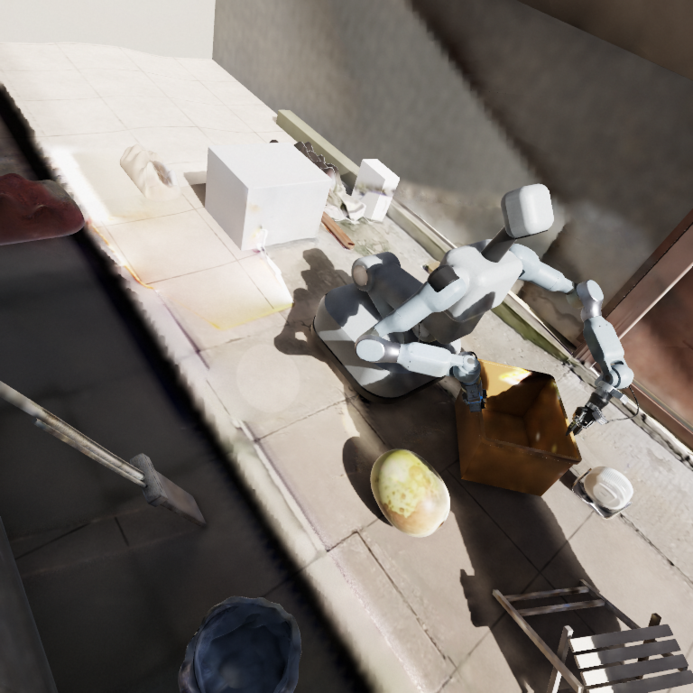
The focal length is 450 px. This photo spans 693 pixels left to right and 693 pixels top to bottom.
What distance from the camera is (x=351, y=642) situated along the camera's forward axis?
1.388m

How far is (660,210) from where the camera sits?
2.113m

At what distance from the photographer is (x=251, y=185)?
7.385 feet

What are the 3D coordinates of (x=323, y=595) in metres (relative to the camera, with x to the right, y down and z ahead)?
(-0.074, 0.802, 1.459)

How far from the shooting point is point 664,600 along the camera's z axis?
172.7 centimetres

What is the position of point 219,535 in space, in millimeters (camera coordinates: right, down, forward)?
(-420, 626, 1497)

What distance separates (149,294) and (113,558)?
1198mm

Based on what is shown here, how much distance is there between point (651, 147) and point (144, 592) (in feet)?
8.773

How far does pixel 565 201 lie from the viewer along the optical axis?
242.0cm

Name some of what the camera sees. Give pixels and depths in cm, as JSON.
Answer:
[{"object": "flat mop", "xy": [148, 483], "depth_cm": 114.7}, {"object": "orange-brown crate", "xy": [506, 453], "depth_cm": 171.0}, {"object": "yellow-green melon", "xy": [398, 483], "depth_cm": 155.9}, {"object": "small white appliance", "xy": [604, 483], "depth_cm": 182.2}, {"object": "slatted seat", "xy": [612, 675], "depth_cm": 123.3}]

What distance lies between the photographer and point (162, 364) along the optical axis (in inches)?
74.66

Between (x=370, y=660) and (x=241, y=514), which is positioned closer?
(x=370, y=660)

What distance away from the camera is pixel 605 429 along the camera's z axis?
2272 millimetres

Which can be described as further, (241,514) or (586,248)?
(586,248)

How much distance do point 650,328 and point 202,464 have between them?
87.59 inches

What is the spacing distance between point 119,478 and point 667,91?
8.850ft

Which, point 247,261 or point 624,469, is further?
point 247,261

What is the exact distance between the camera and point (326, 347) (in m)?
2.104
